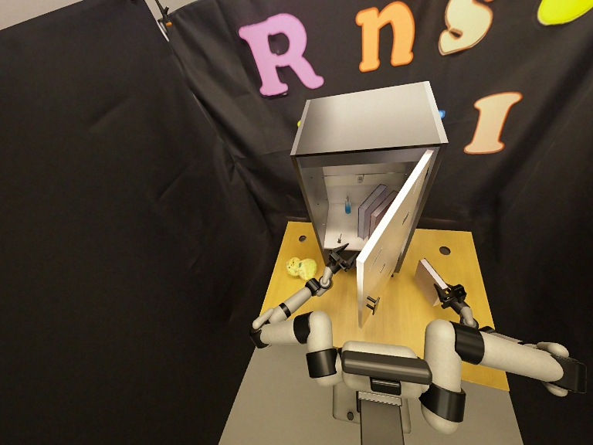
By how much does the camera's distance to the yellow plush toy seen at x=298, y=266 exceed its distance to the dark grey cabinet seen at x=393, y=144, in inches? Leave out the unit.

31.3

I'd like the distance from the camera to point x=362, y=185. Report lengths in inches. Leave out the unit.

43.2

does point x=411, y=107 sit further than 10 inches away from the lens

yes

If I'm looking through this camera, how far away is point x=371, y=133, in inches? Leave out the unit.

23.5

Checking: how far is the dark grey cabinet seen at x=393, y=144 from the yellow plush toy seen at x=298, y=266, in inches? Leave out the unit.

37.8

